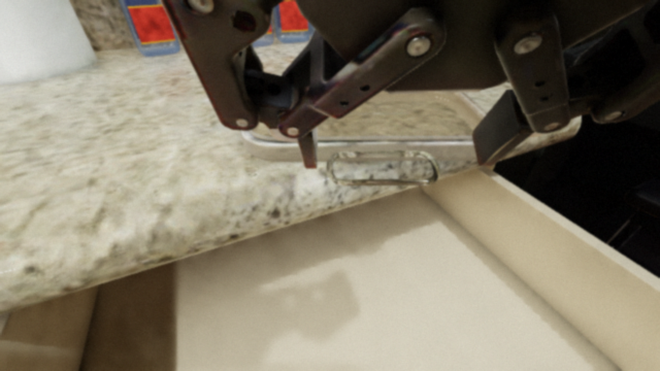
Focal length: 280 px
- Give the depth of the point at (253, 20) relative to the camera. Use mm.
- About 63 millimeters
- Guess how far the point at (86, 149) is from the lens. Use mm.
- About 207 millimeters
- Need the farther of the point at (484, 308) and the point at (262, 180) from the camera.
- The point at (484, 308)
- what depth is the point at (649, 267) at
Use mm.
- About 1023 millimeters
